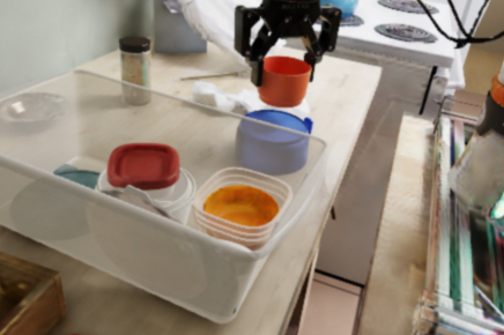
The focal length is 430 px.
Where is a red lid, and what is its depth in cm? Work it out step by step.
Location: (134, 170)
Opposite edges: (107, 166), (180, 166)
Size in pixels = 180 - 107 = 73 px
Physical size ≈ 6.5 cm
Depth = focal length · physical size / size in pixels = 430 · 6.5 / 73 = 38.3 cm
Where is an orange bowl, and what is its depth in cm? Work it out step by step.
Location: (290, 88)
Opposite edges: (262, 77), (307, 87)
Size in pixels = √((307 - 262)² + (87 - 77)²) = 46 px
Physical size ≈ 6.2 cm
Depth = focal length · physical size / size in pixels = 430 · 6.2 / 46 = 58.0 cm
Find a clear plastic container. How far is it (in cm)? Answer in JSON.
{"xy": [82, 103], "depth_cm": 54.7}
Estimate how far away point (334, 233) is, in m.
1.513
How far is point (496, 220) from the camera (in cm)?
53.5
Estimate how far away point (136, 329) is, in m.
0.360
